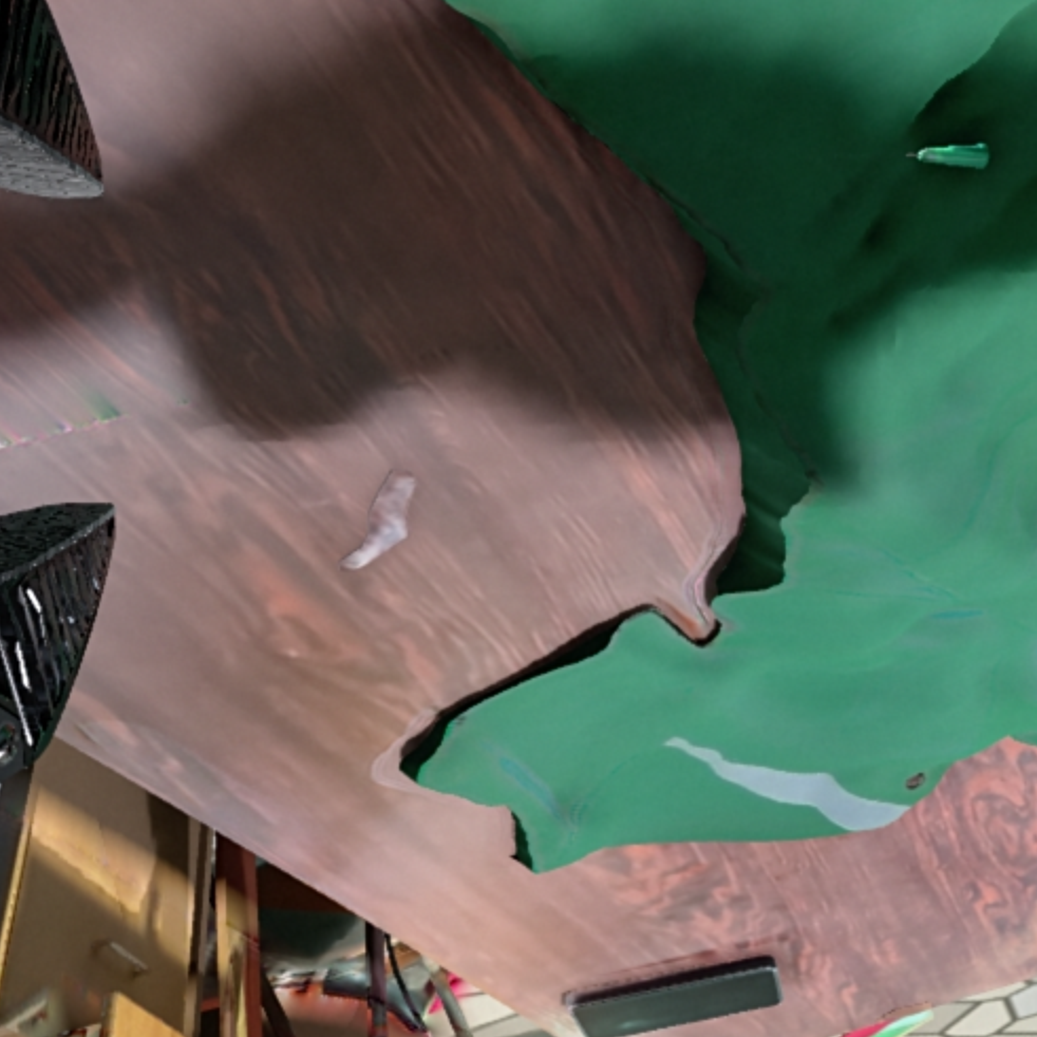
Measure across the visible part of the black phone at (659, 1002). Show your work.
True span ~ 14.9 cm
Edge pixels: (572, 1020), (779, 978)
Span in pixels = sqrt((779 - 572)**2 + (1020 - 978)**2) = 211 px
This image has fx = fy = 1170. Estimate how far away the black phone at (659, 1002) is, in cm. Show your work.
Depth = focal length * true span / span in pixels = 1170 * 14.9 / 211 = 82.6 cm
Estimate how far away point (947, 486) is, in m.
0.446
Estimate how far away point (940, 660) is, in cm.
51.7
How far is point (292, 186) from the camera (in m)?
0.361
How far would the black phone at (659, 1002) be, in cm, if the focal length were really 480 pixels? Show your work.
Depth = focal length * true span / span in pixels = 480 * 14.9 / 211 = 33.9 cm
